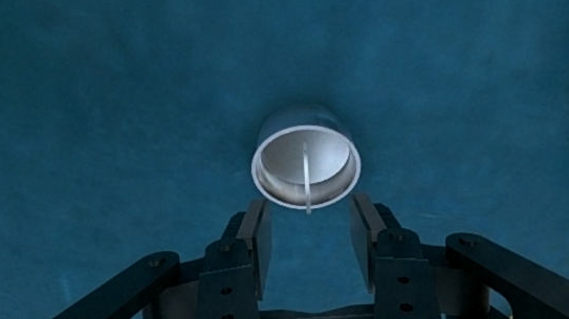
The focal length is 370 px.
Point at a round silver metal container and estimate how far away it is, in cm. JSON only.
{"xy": [315, 140], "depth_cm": 18.2}
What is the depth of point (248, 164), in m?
0.198
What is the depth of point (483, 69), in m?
0.171
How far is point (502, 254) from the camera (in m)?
0.096
